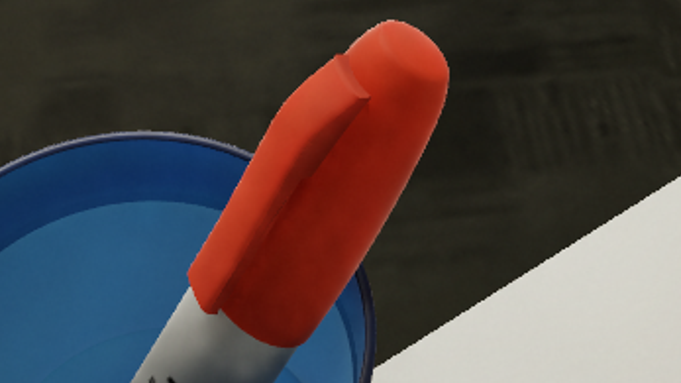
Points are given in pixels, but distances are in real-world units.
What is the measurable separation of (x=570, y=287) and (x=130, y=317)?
10.1 cm

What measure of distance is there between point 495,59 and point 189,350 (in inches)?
37.51

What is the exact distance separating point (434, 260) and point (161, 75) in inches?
11.44

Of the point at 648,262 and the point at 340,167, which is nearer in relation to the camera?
the point at 340,167

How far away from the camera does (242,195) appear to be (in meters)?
0.189

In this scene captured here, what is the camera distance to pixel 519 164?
1072mm

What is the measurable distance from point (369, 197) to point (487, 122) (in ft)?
3.035

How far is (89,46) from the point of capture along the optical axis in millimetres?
1149

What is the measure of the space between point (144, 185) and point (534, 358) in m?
0.104

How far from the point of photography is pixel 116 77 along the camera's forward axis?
112.9 centimetres

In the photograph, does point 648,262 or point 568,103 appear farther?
point 568,103

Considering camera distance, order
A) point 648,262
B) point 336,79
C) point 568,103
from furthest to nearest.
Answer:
point 568,103
point 648,262
point 336,79

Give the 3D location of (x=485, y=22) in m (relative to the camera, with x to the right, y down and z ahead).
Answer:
(0.127, -0.148, 1.161)

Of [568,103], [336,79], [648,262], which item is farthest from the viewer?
[568,103]

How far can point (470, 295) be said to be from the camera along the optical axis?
3.289 feet

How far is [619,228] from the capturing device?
0.307 m

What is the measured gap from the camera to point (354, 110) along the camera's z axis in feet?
0.577

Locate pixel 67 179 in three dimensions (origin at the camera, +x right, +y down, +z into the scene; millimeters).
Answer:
(-45, -2, 222)

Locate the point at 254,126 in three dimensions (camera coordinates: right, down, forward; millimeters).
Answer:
(-71, -53, 1097)

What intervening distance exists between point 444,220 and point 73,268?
81.4cm

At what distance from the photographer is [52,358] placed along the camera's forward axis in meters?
0.251

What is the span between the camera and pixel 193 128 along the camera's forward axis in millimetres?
1096
